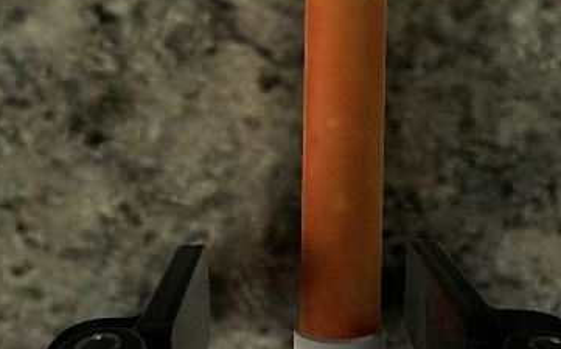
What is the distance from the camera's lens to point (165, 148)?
0.11 m

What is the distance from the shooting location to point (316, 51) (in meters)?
0.09

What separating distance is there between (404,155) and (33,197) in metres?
0.09

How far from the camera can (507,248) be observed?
0.11m

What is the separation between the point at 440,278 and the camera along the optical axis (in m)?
0.08

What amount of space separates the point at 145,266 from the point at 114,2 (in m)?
0.06

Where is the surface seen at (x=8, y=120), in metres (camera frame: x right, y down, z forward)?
(-0.061, -0.012, 0.107)

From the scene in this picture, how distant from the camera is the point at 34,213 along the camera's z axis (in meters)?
0.11

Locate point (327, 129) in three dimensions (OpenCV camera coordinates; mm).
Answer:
(9, -9, 92)

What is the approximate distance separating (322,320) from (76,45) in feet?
0.26

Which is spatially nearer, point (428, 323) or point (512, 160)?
point (428, 323)

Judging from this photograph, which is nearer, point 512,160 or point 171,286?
point 171,286

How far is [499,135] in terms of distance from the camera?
11.3 cm

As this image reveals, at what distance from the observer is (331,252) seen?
92mm

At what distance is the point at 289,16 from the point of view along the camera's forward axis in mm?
110

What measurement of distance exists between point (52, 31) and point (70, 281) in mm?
57

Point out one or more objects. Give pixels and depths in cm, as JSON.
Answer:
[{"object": "orange marker", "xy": [327, 297], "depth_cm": 9.3}]
